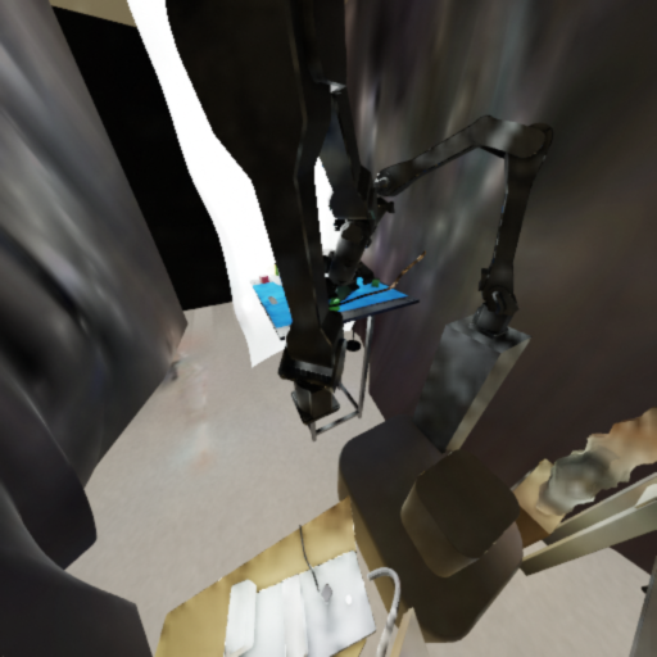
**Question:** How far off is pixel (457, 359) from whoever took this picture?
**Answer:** In camera coordinates, pixel (457, 359) has a depth of 55.8 centimetres.

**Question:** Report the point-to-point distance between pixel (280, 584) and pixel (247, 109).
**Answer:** From pixel (280, 584) to pixel (247, 109) it is 60.5 centimetres.

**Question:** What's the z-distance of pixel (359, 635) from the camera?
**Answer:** The camera is separated from pixel (359, 635) by 30.1 centimetres.

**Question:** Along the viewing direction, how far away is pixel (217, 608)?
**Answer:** The photo places pixel (217, 608) at a depth of 33.5 centimetres.

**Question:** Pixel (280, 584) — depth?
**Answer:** The distance from the camera to pixel (280, 584) is 34.2 centimetres.

